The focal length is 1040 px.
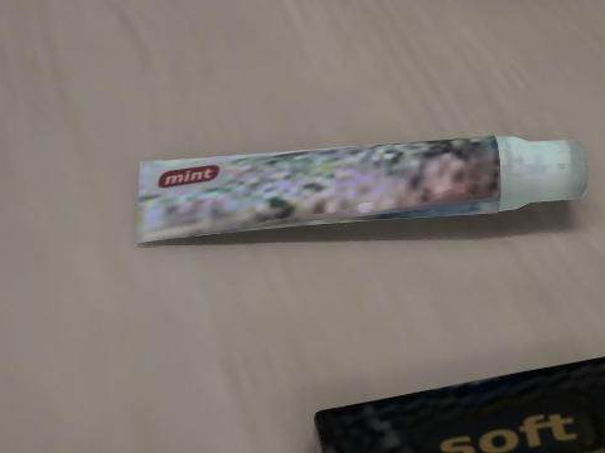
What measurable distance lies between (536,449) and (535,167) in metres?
0.13

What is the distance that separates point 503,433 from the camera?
1.092 feet

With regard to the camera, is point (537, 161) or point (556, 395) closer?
point (556, 395)

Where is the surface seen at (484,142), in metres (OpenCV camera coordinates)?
(0.073, -0.034, 0.419)

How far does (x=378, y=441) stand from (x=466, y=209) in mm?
124

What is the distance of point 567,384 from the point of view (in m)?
0.35

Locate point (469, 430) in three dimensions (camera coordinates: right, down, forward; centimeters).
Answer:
(5.4, 6.6, 33.3)

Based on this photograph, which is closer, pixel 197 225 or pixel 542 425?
pixel 542 425

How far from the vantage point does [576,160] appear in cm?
41.4

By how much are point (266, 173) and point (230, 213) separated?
0.02 meters

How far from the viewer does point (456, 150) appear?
16.51 inches

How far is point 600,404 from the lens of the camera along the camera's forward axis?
13.40 inches

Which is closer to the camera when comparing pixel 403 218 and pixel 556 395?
pixel 556 395

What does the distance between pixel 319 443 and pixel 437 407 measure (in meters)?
0.04

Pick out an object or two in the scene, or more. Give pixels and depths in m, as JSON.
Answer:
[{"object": "floral toothpaste tube", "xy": [173, 199], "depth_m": 0.436}]

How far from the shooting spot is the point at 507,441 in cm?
33.1

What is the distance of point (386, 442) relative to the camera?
0.33 m

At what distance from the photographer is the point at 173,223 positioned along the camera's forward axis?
1.401 ft
